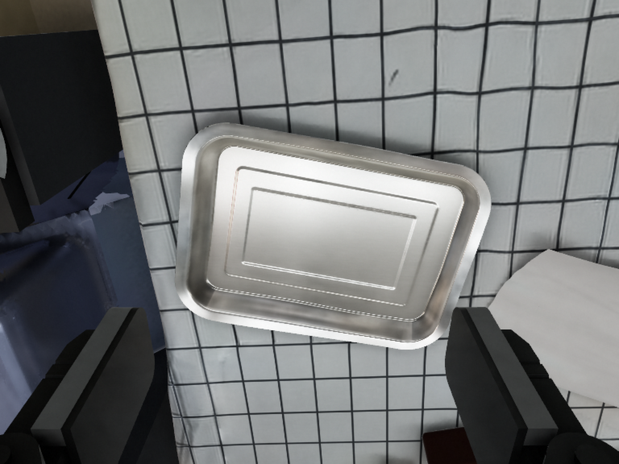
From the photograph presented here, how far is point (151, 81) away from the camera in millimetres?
371

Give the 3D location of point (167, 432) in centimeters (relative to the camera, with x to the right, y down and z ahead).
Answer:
(-21.2, 30.0, 70.1)

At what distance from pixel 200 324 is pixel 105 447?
0.390 meters

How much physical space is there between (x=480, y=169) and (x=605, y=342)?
228mm

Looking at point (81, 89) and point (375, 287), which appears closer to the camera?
point (375, 287)

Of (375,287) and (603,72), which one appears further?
(375,287)

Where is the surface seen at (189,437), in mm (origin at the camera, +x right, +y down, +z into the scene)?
(-138, 236, 539)

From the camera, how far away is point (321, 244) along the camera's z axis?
1.398 feet

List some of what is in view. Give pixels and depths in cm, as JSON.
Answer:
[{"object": "metal tray", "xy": [369, 239], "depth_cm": 42.2}]

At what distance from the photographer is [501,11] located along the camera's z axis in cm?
34.2

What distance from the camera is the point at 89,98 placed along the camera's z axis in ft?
1.699

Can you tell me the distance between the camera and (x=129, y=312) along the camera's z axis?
0.106 m

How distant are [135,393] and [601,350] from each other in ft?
1.616

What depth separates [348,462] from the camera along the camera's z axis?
549 mm

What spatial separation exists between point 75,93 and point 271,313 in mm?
308

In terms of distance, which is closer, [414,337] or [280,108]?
[280,108]

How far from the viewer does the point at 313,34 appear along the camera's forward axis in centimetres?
35.3

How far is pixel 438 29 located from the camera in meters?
0.348
